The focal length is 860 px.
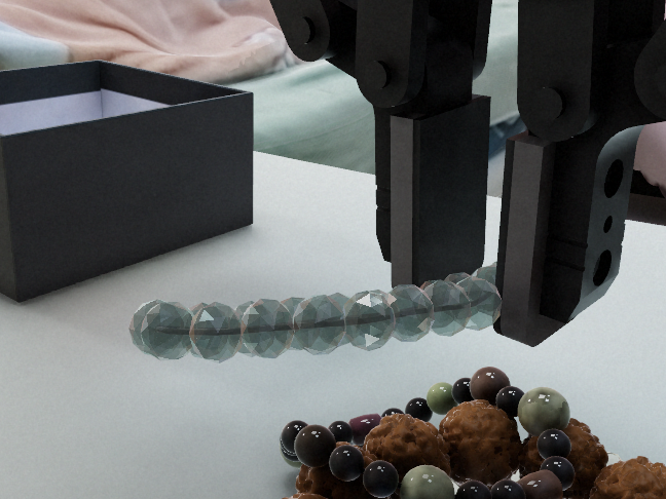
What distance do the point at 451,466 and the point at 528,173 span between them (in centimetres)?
8.1

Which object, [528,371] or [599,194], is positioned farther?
[528,371]

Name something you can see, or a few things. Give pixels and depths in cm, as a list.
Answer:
- grey green bead bracelet (342, 321): 12.8 cm

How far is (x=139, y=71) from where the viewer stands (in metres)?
0.392

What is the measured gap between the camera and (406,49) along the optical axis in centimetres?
14.4

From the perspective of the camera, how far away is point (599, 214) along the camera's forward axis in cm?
13.9

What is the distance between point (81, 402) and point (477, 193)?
0.422 feet

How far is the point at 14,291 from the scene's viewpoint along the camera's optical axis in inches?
11.30

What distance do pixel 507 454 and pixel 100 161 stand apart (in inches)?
7.12

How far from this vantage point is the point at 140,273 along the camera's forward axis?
31.9cm

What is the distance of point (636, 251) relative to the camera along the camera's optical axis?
0.361 m

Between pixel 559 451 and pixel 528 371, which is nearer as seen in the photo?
pixel 559 451

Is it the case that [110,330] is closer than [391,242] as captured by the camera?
No

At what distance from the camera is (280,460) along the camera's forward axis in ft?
0.697

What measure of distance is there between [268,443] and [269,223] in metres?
0.171

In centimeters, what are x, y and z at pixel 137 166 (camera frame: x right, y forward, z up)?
(-7.2, 31.4, 3.1)

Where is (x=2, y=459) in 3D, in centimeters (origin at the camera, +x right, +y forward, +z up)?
(-8.1, 20.8, -5.1)

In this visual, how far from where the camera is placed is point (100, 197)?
30.4 centimetres
